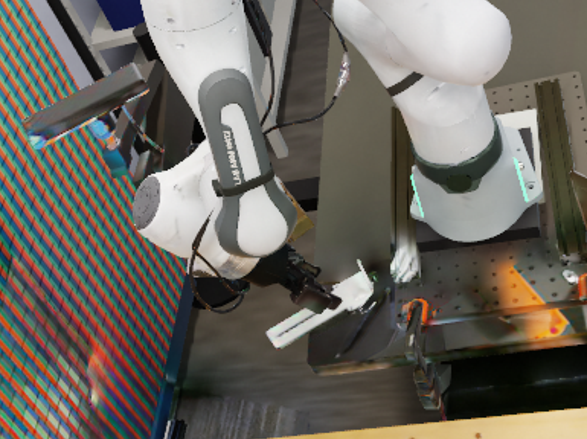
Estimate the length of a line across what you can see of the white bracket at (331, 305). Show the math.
True size ≈ 17.1 cm
Endpoints: (276, 348), (367, 278)
Size in the image = √((367 - 276)² + (348 - 278)²) = 115 px
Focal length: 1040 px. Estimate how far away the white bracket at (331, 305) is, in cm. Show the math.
Depth = focal length · true size / size in the image = 1040 · 17.1 / 115 = 154.6 cm
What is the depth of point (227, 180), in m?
1.186
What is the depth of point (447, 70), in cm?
121.1
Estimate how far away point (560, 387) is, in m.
1.457
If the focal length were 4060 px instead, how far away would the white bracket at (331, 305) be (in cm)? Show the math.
Depth = focal length · true size / size in the image = 4060 · 17.1 / 115 = 603.7 cm
